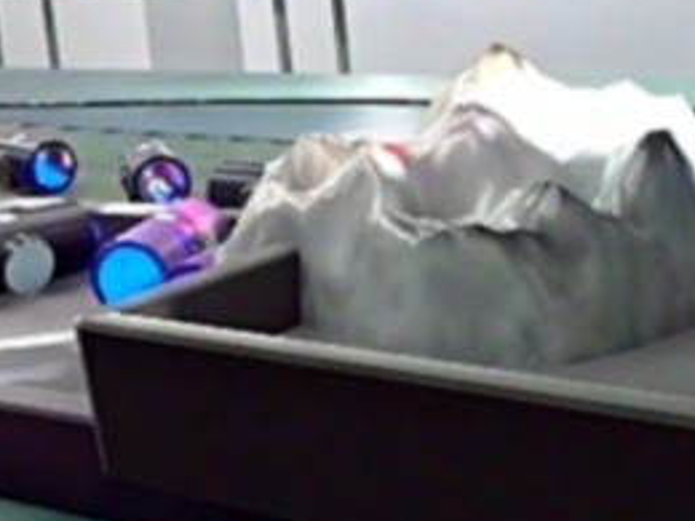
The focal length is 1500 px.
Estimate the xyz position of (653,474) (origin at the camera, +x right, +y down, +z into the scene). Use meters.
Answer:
(0.068, 0.048, 0.335)

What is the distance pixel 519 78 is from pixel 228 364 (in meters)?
0.238

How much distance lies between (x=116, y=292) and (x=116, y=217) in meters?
0.161

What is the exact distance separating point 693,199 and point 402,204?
97 mm

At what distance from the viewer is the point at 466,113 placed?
21.10 inches

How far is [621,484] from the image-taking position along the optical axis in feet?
1.122

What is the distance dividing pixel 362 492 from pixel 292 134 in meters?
1.039

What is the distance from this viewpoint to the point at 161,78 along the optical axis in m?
2.020

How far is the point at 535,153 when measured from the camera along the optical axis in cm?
51.9

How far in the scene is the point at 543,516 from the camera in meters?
0.360

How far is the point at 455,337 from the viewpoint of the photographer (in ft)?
1.523

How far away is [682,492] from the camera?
1.088 feet

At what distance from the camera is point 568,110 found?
0.543 meters

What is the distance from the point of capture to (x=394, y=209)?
0.501 m

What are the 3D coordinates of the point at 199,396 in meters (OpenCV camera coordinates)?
(-0.042, 0.039, 0.427)

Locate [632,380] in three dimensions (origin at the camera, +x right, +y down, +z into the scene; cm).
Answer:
(8.2, 3.5, 43.3)

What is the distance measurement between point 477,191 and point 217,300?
0.315ft
